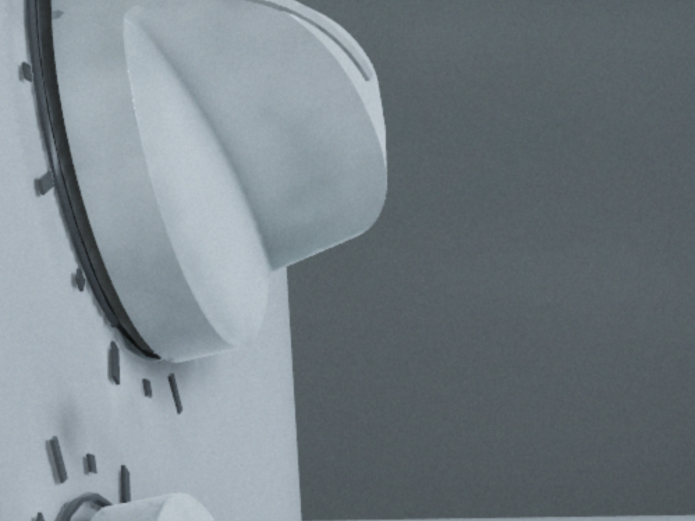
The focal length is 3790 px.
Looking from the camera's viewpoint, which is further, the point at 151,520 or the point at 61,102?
the point at 61,102

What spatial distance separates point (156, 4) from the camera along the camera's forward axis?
387 mm

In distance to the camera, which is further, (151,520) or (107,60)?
(107,60)

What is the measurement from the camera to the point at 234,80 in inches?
15.54

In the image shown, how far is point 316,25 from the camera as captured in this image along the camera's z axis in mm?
393

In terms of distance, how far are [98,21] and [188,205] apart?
0.021m

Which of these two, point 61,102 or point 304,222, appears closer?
point 61,102

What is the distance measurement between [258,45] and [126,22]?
15 mm

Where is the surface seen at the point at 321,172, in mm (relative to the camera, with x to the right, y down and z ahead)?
(-3, -10, 408)

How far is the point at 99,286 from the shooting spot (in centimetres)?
39.1

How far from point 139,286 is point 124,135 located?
0.017 metres

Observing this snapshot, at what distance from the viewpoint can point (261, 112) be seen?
1.308 feet

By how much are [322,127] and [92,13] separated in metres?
0.030

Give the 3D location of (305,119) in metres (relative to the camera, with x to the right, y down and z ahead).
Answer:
(-0.004, -0.015, 0.401)

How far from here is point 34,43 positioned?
0.386m

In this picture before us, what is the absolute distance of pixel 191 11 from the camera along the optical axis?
0.388 metres

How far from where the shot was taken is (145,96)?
0.385m

